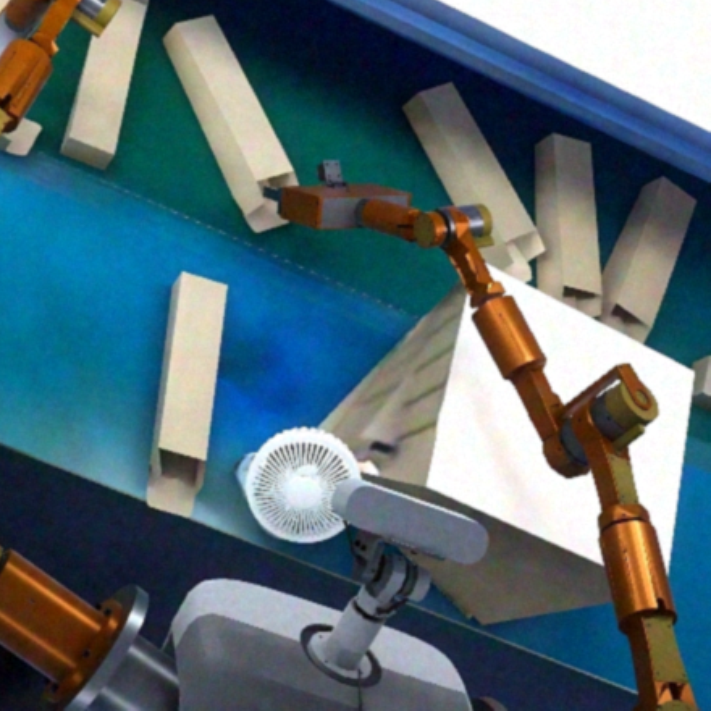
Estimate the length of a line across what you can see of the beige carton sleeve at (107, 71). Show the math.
Actual size: about 6.8 cm
Endpoints: (84, 65), (130, 78)
Size in the image = sqrt((130 - 84)^2 + (78 - 65)^2) = 48 px
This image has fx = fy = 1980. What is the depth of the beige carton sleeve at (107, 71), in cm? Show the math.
Depth = focal length * actual size / size in the image = 1980 * 6.8 / 48 = 280.5 cm
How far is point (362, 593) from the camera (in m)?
1.940
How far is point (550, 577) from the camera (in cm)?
255.4
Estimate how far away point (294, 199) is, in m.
2.616
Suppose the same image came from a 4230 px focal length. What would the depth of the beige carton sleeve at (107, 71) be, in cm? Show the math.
Depth = focal length * actual size / size in the image = 4230 * 6.8 / 48 = 599.2 cm
